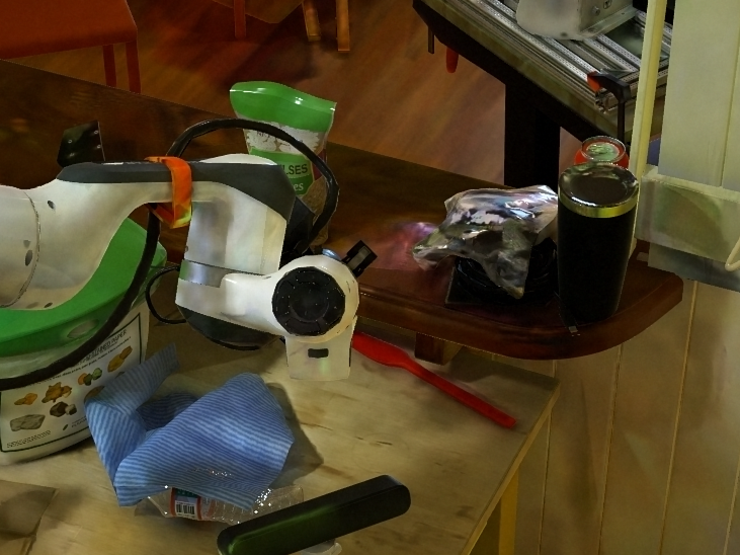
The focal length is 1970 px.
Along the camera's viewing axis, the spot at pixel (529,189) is 7.8 feet out.
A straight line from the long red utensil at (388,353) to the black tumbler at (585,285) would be 1.1 feet long.
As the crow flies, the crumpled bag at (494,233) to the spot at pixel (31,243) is 2.3 feet.
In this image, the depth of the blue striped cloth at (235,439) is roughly 7.5 feet.
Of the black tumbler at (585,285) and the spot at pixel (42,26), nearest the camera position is the black tumbler at (585,285).
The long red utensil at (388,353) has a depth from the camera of 8.1 feet.
